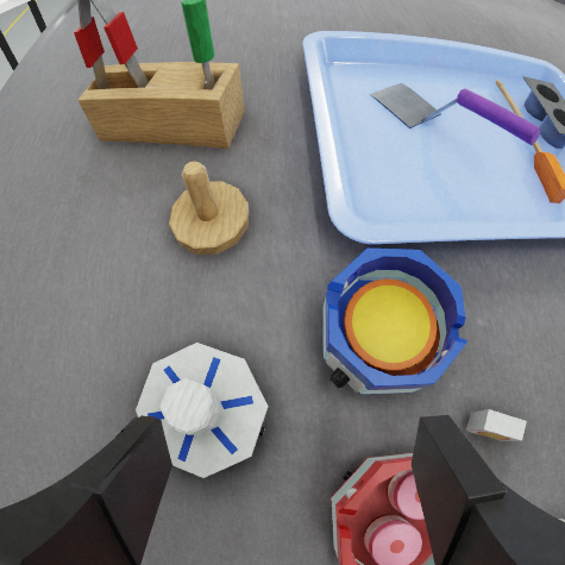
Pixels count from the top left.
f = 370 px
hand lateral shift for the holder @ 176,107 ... Left by 9.8 centimeters
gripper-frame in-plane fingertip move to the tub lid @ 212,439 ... Left by 4.9 centimeters, then down by 6.4 centimeters
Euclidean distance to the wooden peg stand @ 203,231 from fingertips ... 17.9 centimeters
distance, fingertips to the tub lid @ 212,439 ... 10.4 centimeters
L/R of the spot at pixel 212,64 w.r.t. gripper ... Left
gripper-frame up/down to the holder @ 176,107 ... Up by 13.0 centimeters
